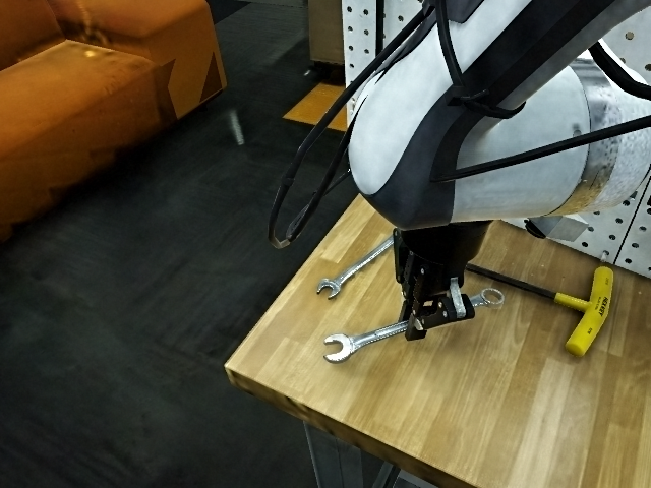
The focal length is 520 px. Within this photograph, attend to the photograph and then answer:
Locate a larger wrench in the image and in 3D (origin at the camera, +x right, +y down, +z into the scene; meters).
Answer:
(380,334), at (0.059, 0.097, 0.554)

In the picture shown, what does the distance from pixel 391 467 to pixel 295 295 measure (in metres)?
0.60

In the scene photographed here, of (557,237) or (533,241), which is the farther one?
(533,241)

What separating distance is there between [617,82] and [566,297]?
1.429 ft

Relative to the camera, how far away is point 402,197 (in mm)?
274

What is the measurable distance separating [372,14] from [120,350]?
125.6 cm

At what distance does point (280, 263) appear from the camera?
1741 millimetres

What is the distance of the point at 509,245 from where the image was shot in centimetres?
68.0

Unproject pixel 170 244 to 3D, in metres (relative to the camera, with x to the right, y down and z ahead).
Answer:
(-0.553, 0.002, 1.859)

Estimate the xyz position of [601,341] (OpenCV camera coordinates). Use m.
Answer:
(0.299, 0.105, 0.564)

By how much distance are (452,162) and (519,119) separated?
0.04 meters

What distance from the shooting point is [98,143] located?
1963mm

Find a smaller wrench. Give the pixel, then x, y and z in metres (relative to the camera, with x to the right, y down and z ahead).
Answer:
[336, 292], at (0.013, 0.059, 0.639)

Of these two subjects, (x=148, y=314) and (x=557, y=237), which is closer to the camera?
(x=557, y=237)

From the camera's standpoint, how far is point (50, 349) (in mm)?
1561

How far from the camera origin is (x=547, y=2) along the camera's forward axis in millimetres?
177

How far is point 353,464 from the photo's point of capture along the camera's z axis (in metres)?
0.71

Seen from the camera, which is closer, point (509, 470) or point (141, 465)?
point (509, 470)

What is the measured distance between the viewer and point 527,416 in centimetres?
50.9
